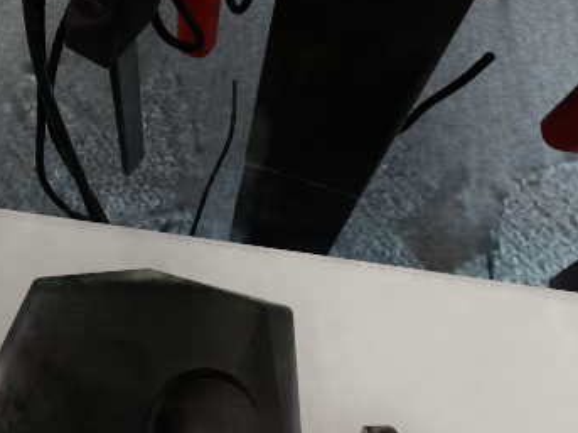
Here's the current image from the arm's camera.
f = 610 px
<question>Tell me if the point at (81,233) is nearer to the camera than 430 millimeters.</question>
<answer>yes</answer>
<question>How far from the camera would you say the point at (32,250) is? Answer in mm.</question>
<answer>177</answer>
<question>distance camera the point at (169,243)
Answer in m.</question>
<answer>0.186</answer>
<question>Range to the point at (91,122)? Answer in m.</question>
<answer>1.039</answer>
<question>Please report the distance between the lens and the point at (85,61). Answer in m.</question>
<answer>1.094</answer>
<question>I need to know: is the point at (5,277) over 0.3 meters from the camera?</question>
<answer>no</answer>
